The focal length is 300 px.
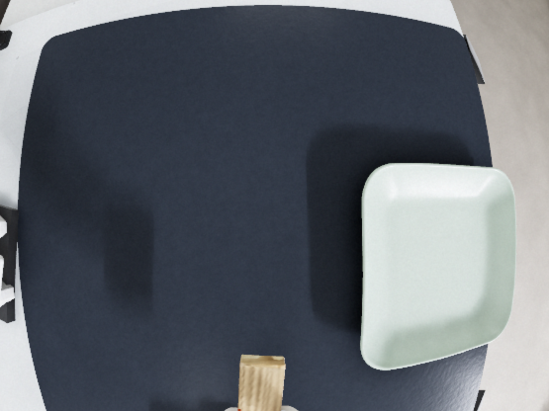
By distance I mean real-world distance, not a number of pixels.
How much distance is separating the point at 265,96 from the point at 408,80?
115 millimetres

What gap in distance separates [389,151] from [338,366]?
0.158 metres

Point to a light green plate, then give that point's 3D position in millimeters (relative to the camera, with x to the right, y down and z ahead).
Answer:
(470, 252), at (152, 37, 198)

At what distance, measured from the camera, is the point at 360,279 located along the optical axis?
19.7cm

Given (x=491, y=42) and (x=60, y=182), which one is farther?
(x=491, y=42)

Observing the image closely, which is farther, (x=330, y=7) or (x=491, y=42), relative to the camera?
(x=491, y=42)

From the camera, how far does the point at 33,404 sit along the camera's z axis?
175 mm

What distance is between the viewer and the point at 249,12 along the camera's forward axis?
0.673 ft

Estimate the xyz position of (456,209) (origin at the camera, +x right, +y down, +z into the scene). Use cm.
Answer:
(13.7, 0.4, 19.9)

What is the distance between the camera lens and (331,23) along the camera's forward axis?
0.683ft

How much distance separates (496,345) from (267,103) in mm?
1416

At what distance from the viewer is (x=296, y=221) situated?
0.647ft

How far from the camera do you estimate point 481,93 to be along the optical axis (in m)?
1.027

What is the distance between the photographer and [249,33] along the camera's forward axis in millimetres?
204

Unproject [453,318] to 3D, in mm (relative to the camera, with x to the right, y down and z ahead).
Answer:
(139, 87, 194)

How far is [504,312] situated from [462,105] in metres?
0.174

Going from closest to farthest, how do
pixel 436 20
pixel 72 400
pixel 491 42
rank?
pixel 72 400
pixel 436 20
pixel 491 42

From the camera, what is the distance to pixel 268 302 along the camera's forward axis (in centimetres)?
19.3
